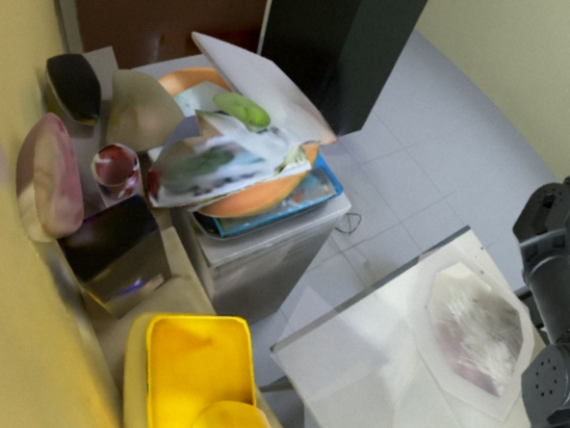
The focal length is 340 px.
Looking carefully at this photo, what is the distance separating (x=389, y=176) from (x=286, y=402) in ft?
4.455

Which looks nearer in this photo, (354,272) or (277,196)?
(277,196)

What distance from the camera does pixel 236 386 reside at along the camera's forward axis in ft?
1.149

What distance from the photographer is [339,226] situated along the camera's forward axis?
1.713m

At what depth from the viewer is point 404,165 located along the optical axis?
6.699 ft

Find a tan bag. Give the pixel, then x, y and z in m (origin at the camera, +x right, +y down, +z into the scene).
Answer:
[148,106], at (-0.236, -0.183, 0.544)

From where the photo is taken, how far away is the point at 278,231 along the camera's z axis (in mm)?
633

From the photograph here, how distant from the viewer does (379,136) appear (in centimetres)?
212.8

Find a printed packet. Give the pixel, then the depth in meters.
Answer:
[199, 164], 0.471 meters

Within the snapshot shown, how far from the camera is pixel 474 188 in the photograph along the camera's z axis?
2086mm

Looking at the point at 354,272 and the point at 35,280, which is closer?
the point at 35,280

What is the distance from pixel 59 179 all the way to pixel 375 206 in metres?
1.691

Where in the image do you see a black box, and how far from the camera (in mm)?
[114, 249], 327 mm

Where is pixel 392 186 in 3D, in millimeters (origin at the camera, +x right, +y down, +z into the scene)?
(622, -158, 1929)

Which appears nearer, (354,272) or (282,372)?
(282,372)

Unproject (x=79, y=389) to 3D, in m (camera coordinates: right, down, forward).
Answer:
(-0.196, 0.167, 0.258)

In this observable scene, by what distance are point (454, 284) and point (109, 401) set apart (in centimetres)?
64.0

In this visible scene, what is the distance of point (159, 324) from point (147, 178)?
0.200 metres

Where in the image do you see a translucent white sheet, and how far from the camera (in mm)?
[309, 334], 537 mm

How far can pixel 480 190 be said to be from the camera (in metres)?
2.093

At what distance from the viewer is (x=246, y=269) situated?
69.1 centimetres
